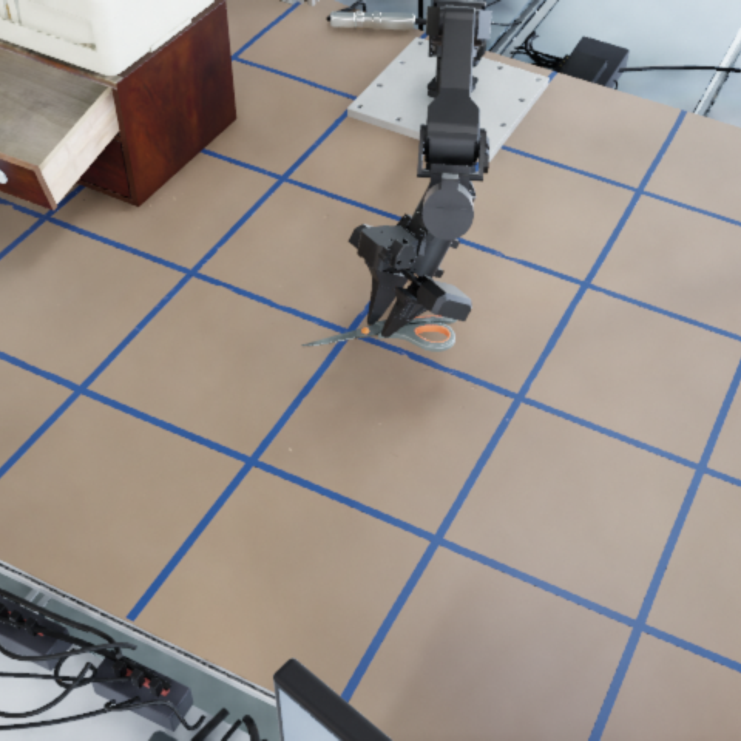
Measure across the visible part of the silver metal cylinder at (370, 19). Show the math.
Actual span ≈ 14.7 cm
Edges: (330, 18), (415, 21)
Apparent span = √((415 - 330)² + (21 - 18)²) = 85 px
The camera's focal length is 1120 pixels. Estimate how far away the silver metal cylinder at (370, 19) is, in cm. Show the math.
Depth = focal length × actual span / apparent span = 1120 × 14.7 / 85 = 193.7 cm
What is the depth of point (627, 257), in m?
1.60
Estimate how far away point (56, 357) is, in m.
1.41
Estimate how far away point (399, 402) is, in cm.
139.1
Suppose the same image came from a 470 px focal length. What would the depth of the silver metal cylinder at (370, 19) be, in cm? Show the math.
Depth = focal length × actual span / apparent span = 470 × 14.7 / 85 = 81.3 cm
